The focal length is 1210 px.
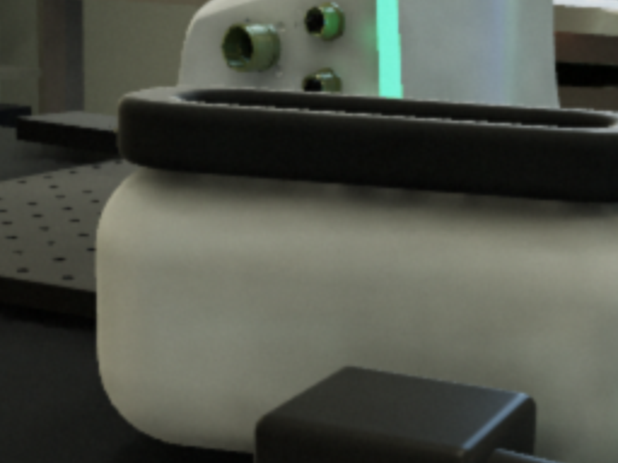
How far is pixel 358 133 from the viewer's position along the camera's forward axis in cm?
34.1

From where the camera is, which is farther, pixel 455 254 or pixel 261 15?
pixel 261 15

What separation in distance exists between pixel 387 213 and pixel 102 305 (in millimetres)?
95

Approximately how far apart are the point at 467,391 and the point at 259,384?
0.08m

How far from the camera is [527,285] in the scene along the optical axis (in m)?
0.33

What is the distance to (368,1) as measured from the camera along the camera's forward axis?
0.55 meters

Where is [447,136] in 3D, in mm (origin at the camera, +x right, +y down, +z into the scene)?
(38, -26, 334)

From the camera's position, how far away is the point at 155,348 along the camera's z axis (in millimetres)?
368

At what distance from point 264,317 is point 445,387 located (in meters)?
0.07

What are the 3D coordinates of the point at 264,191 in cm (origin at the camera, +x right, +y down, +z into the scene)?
(-1.3, -1.2, 36.1)

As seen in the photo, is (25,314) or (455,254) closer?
(455,254)

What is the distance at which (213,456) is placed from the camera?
1.348 feet

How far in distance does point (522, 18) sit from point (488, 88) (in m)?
0.04

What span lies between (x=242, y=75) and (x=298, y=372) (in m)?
0.27

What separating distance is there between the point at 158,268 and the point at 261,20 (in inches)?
10.00

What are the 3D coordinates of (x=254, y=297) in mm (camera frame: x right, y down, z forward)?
(-16, 19, 356)

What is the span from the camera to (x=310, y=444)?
0.28m

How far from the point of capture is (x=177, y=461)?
1.334ft

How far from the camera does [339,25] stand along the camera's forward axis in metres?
0.56

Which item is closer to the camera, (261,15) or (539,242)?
(539,242)

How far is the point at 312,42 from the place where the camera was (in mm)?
571
